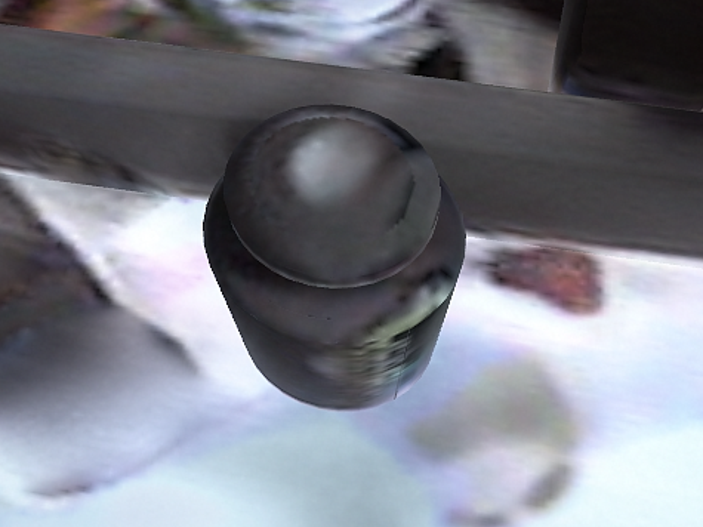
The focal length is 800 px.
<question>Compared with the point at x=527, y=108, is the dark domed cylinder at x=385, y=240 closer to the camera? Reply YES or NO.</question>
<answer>YES</answer>
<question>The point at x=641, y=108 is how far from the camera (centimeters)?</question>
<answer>19.0 centimeters</answer>
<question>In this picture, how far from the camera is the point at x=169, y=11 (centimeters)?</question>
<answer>25.1 centimeters</answer>
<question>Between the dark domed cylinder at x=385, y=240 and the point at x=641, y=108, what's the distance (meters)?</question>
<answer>0.090 meters</answer>
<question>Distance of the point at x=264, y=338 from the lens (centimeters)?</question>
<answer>16.3 centimeters</answer>
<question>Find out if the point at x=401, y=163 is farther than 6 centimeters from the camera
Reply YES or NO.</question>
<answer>YES</answer>
